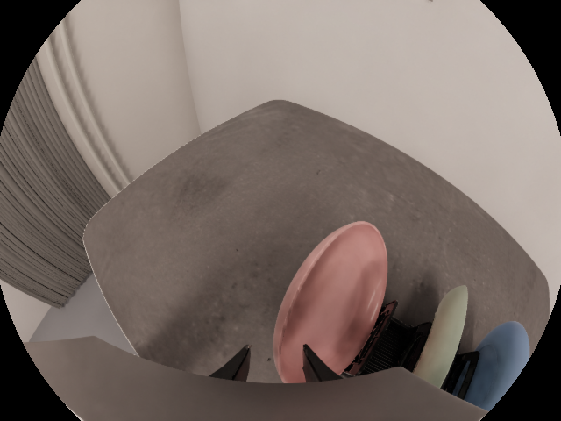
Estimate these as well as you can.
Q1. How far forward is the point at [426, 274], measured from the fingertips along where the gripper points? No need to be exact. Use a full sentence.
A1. The gripper's remaining advance to be level with the point at [426, 274] is 7 inches.

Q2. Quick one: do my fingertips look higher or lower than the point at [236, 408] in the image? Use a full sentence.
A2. The fingertips are higher in the image.

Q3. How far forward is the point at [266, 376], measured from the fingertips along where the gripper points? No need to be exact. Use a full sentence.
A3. The gripper's remaining advance to be level with the point at [266, 376] is 3 inches.

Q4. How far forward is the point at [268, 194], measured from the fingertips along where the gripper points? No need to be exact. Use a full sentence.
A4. The gripper's remaining advance to be level with the point at [268, 194] is 11 inches.

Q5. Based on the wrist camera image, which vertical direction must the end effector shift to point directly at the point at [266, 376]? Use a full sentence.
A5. In image space, the end effector points at the point at [266, 376] after moving down.

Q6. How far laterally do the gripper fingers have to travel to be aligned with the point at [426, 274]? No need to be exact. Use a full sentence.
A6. Lining my fingers up with the point at [426, 274] takes a sideways move of 11 inches right.

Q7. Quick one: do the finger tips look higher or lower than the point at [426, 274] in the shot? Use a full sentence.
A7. The finger tips are lower in the shot.

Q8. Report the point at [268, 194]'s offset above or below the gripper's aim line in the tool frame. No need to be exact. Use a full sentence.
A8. The vertical component of the point at [268, 194]'s offset from the gripper axis, in the wrist image, is 5 inches up.

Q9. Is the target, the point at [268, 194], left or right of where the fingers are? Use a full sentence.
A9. In the photo, the point at [268, 194] is found to the left of the gripper.

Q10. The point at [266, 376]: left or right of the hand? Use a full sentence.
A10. To grasp the point at [266, 376], the jaws have to slide left.

